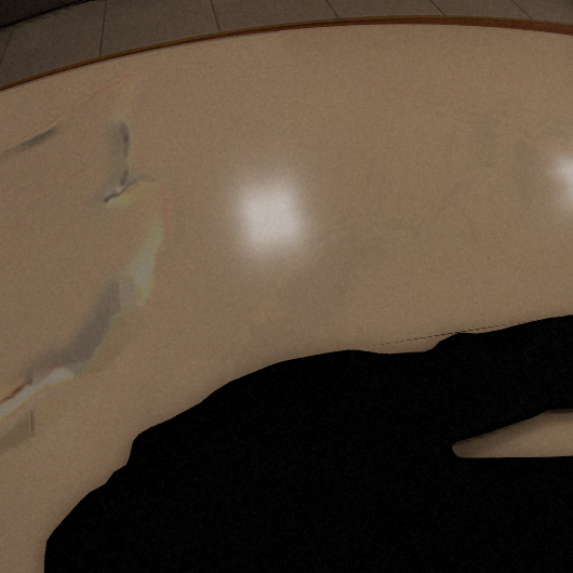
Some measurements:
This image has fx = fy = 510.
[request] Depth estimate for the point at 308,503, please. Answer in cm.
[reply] 21.8 cm
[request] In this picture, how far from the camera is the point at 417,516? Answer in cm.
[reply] 21.2 cm
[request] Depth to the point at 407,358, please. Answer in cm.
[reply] 24.9 cm
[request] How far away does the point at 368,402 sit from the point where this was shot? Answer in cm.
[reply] 24.1 cm
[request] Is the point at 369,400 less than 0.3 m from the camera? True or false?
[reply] true
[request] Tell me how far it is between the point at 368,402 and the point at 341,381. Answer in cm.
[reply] 1.7 cm
